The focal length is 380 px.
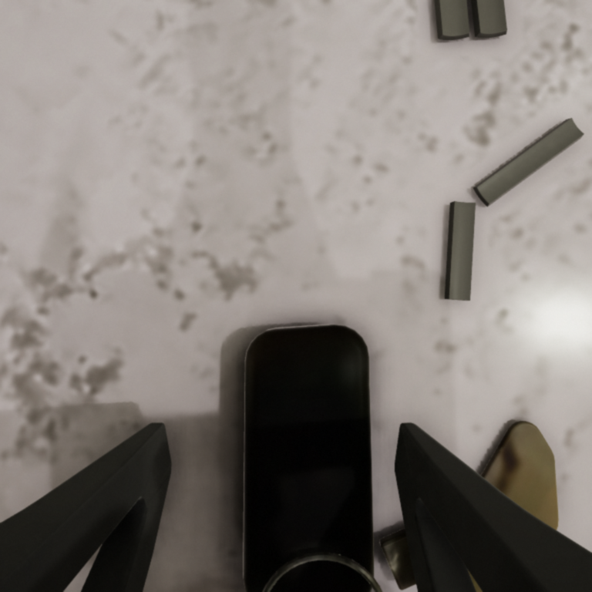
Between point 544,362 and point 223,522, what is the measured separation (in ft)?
0.310

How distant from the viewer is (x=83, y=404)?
10.1 centimetres

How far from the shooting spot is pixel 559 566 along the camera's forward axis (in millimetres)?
41

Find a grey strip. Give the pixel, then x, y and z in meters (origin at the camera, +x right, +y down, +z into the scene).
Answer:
[445,12], at (0.040, -0.076, 0.102)

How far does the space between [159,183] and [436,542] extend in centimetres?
10.4

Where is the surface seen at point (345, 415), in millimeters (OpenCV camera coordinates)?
(11, 28, 88)

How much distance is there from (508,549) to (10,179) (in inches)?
5.19

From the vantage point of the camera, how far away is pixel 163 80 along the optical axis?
0.104 metres

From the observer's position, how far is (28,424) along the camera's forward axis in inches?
3.95

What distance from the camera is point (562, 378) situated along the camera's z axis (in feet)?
0.332

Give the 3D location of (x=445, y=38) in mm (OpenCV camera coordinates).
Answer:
(40, -69, 102)

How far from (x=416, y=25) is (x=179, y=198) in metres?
0.080

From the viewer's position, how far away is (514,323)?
102 mm

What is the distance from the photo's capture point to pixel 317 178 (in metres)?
0.103

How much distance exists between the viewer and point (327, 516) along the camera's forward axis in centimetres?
8.7

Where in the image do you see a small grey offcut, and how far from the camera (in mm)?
[504,183], 101 mm
